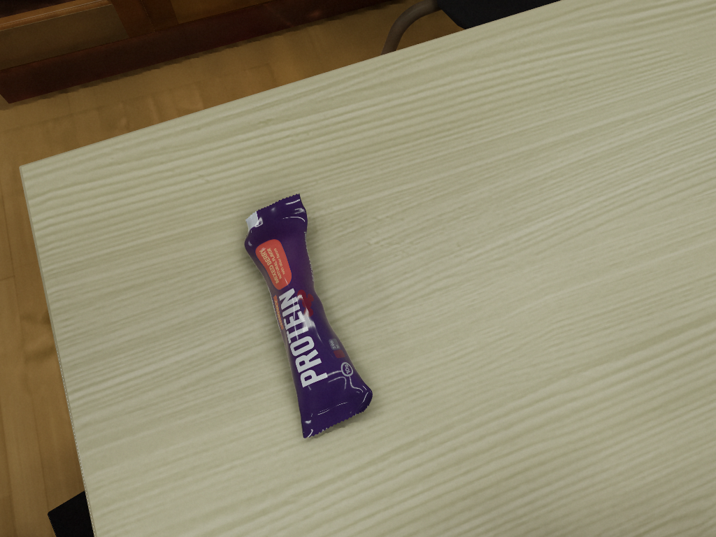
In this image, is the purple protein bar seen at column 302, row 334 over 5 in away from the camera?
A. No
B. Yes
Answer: B. Yes
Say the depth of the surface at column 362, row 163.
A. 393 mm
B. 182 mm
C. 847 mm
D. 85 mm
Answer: A. 393 mm
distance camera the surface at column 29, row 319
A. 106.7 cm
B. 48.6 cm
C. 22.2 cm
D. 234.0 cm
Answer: A. 106.7 cm
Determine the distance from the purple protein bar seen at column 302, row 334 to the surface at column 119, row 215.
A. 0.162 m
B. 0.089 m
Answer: A. 0.162 m
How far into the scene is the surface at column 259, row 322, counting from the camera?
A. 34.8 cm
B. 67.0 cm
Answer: A. 34.8 cm
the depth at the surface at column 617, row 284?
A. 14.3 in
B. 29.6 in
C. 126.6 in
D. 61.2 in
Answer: A. 14.3 in
